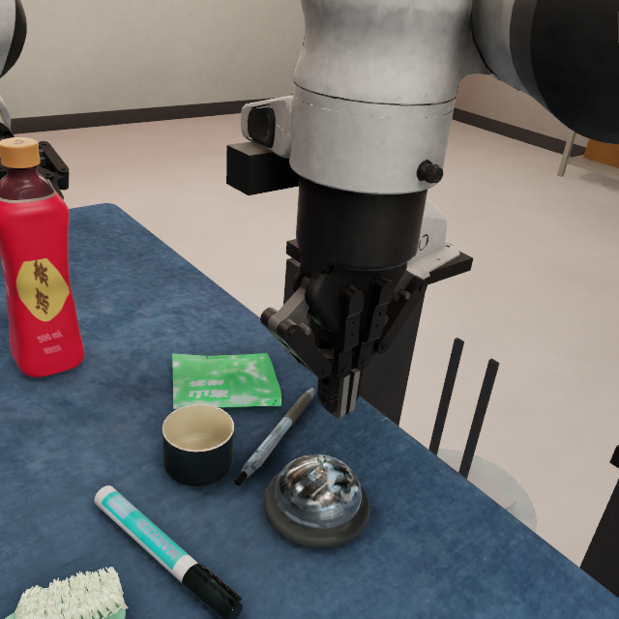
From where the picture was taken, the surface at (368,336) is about 41.7 cm away.
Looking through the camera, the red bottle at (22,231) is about 54.2 cm away.
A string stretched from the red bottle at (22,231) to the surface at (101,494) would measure 23.0 cm.
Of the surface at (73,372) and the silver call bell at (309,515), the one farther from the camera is the surface at (73,372).
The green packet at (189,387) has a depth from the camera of 61.8 cm.
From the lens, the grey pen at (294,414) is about 58.8 cm away.
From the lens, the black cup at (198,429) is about 55.3 cm away.
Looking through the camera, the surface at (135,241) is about 90.3 cm away.
